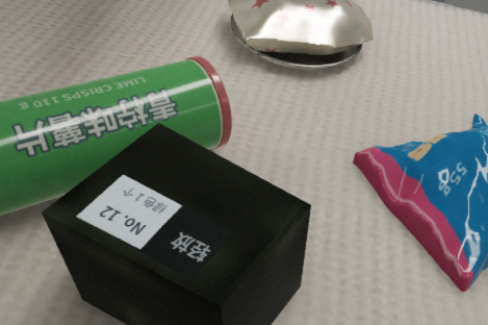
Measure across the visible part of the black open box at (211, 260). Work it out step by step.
Real size ~ 13.8 cm
Endpoints: (77, 185), (287, 303)
Apparent size = sqrt((287 - 77)**2 + (303 - 185)**2) = 241 px
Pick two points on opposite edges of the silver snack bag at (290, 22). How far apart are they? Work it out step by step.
Real size ~ 14.6 cm
Endpoints: (234, 18), (372, 28)
Apparent size = sqrt((372 - 234)**2 + (28 - 18)**2) = 138 px
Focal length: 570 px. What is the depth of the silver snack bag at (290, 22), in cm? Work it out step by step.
Depth = focal length * real size / apparent size = 570 * 14.6 / 138 = 60.3 cm
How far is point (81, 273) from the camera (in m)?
0.307
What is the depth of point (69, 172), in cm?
36.0
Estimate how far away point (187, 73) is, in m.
0.407
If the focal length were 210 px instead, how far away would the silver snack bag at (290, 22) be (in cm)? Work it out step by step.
Depth = focal length * real size / apparent size = 210 * 14.6 / 138 = 22.2 cm
